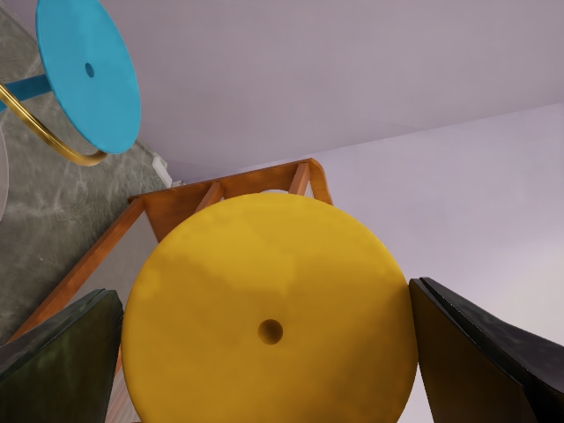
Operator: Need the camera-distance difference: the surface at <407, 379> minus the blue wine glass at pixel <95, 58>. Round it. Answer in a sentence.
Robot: My estimate is -11cm.
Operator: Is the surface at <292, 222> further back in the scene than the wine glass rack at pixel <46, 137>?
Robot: No
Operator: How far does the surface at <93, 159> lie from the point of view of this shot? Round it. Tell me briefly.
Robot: 24cm or so.
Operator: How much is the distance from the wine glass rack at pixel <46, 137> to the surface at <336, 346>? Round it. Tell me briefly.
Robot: About 14cm apart.
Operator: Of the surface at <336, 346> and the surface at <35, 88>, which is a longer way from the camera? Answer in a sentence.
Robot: My answer is the surface at <35, 88>.
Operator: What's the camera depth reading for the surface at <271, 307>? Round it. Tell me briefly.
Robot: Roughly 15cm from the viewpoint.
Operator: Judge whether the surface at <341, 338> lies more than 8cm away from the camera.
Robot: Yes
